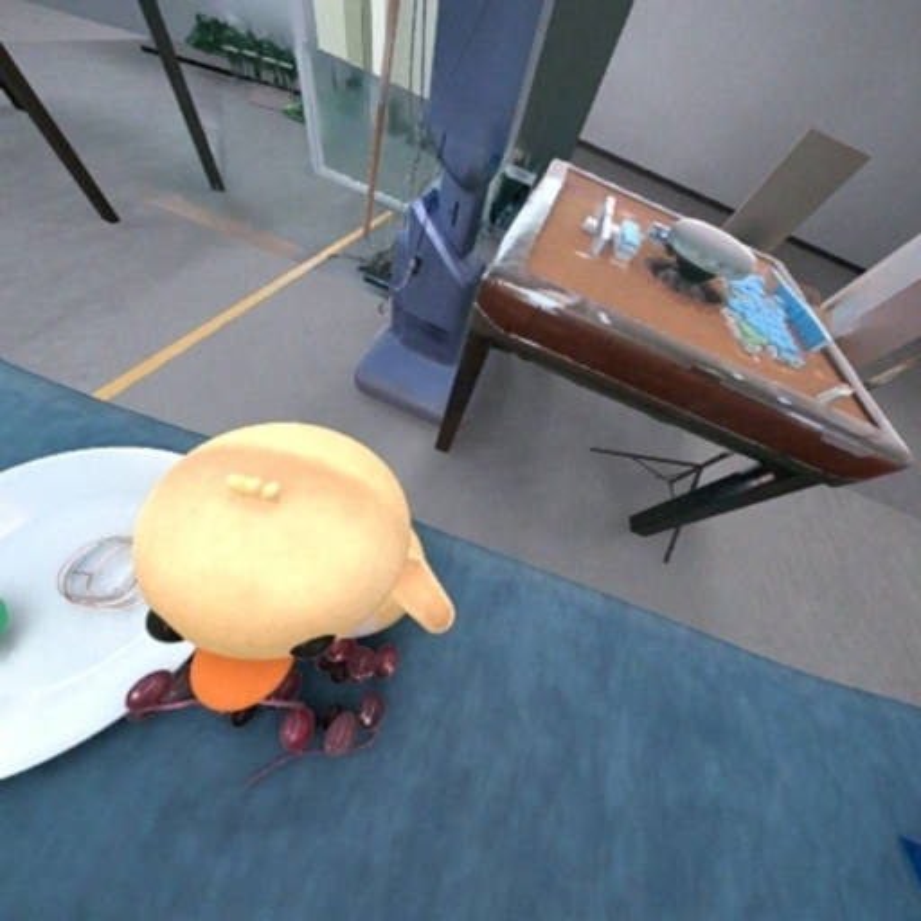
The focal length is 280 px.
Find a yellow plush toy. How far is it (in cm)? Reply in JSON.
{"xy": [259, 540], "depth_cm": 6.9}
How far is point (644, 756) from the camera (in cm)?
23.0
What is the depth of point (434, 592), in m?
0.16
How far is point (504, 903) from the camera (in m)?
0.18
